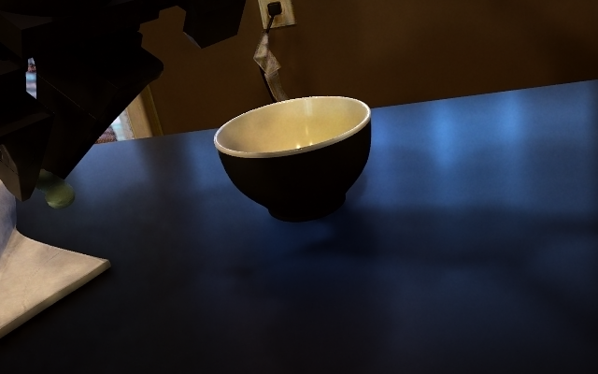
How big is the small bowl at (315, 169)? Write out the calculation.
Physical size ~ 9.8 cm
Opposite edges: (227, 174), (370, 146)
Size in pixels = sqrt((370 - 227)**2 + (174 - 146)**2) = 146 px
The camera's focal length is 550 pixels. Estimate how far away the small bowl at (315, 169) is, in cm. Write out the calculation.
Distance = focal length * physical size / size in pixels = 550 * 9.8 / 146 = 36.9 cm
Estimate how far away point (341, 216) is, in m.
0.390
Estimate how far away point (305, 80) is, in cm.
120.6
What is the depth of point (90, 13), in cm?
18.1
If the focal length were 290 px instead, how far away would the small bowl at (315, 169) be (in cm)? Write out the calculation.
Distance = focal length * physical size / size in pixels = 290 * 9.8 / 146 = 19.5 cm
